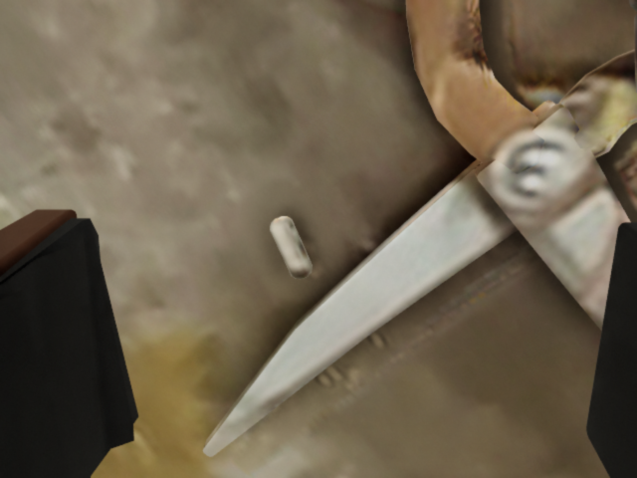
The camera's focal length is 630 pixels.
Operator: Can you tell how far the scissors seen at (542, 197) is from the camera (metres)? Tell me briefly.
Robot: Estimated at 0.119 metres.
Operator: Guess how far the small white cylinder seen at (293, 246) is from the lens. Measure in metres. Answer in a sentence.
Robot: I'd estimate 0.132 metres.
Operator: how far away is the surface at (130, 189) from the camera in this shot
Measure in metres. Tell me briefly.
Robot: Maybe 0.134 metres.
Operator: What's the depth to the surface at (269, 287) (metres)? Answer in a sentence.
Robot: The depth is 0.141 metres.
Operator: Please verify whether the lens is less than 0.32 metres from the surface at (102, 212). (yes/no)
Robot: yes
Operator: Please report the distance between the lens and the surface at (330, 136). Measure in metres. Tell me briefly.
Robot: Looks like 0.127 metres.
